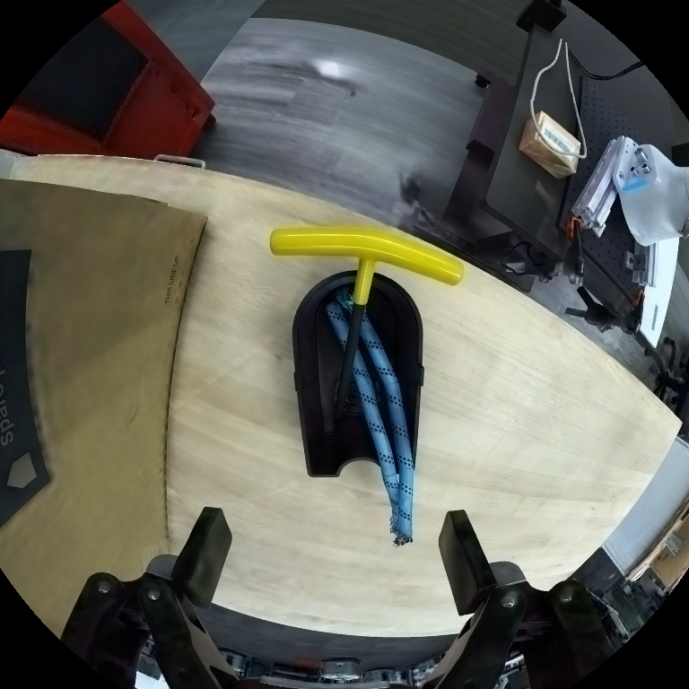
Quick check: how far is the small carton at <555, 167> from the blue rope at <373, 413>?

Approx. 18.8 inches

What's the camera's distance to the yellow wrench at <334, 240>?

Approx. 6.5 inches

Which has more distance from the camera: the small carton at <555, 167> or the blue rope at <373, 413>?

The small carton

